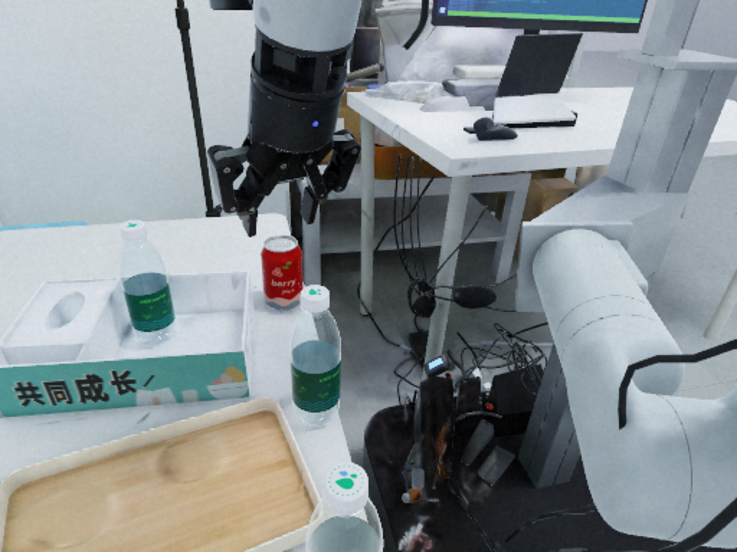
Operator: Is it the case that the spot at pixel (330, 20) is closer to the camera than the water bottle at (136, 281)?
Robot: Yes
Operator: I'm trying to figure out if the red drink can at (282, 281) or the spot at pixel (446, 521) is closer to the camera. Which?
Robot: The red drink can at (282, 281)
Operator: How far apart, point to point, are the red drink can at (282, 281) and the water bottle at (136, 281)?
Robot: Around 21.5 cm
